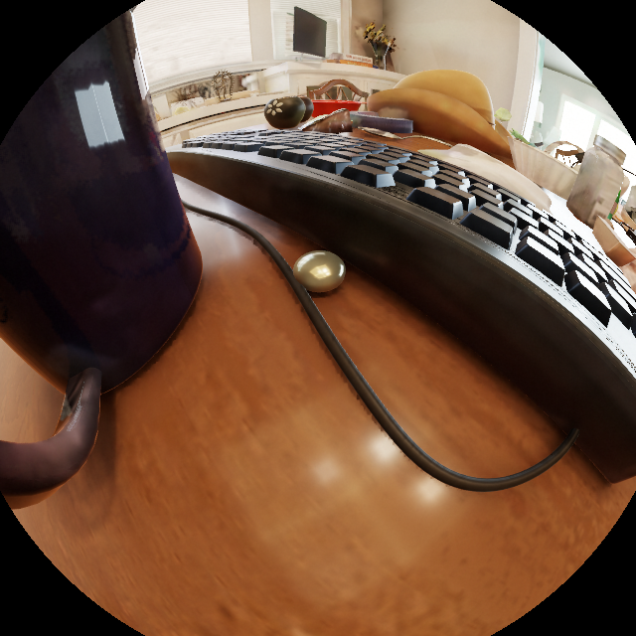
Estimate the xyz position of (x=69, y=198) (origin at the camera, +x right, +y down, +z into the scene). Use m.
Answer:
(-0.048, -0.023, 0.026)

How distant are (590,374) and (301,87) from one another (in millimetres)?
1758

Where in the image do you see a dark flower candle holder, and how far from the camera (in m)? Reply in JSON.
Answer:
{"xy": [279, 113], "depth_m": 0.276}

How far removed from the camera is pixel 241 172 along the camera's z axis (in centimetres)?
10.0

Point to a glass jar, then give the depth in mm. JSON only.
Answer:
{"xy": [573, 204], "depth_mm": 152}

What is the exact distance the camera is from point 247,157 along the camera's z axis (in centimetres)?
10.0

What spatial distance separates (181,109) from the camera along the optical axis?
864mm

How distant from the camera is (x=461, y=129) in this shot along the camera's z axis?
26.3cm

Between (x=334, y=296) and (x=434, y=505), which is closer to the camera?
(x=434, y=505)

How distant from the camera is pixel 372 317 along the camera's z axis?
7.3 cm

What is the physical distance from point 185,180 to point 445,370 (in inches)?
8.95

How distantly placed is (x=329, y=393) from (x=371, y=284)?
1.58 inches

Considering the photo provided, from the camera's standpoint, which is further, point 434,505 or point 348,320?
point 348,320

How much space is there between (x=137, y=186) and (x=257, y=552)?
8.6 cm

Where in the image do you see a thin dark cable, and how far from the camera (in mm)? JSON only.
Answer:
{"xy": [372, 399], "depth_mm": 54}

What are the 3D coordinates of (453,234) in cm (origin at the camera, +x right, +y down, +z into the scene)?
(3.3, -2.0, 5.2)

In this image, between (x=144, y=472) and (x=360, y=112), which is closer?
(x=144, y=472)

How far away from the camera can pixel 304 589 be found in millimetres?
29

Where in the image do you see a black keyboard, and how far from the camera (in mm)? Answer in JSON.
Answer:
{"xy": [307, 182], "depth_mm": 76}

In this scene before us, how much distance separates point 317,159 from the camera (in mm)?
85

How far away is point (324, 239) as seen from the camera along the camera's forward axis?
3.48 inches

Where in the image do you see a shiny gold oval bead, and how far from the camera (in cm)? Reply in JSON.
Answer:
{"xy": [327, 278], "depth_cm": 7.4}
